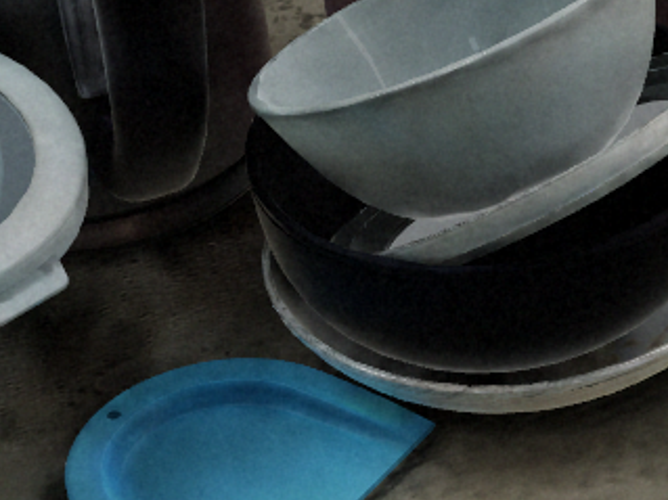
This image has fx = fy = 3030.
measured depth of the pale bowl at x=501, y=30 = 1.100 m
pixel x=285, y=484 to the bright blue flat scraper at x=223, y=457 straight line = 0.027 m
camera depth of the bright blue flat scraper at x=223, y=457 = 1.030 m
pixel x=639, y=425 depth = 1.030 m
